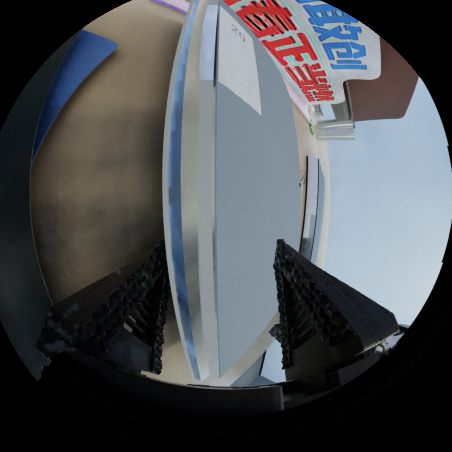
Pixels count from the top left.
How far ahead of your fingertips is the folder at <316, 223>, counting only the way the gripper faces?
20.2 centimetres
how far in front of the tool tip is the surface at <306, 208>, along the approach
21.9 centimetres
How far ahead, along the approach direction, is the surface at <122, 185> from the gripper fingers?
0.7 centimetres
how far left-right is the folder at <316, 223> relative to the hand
Right by 19.6 centimetres
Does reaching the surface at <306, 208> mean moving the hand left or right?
Right
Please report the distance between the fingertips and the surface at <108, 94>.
12.4 centimetres
